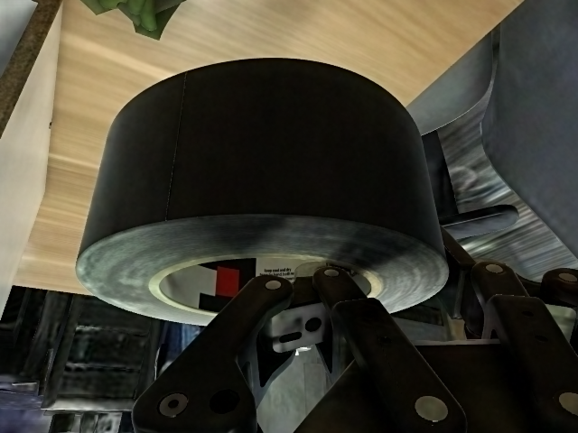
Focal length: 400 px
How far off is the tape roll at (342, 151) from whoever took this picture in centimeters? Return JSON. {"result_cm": 10.2}
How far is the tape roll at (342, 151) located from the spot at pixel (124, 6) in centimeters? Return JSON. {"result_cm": 21.6}
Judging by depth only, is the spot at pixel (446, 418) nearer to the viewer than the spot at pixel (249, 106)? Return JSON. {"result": true}
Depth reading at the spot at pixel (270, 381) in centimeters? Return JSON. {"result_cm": 11.5}
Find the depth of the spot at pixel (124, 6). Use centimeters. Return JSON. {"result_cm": 24.5}
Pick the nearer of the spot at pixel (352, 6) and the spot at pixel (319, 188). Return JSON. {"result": "spot at pixel (319, 188)"}
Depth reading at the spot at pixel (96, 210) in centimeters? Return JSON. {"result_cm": 11.3}
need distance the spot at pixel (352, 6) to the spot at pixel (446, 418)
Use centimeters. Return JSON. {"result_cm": 30.7}
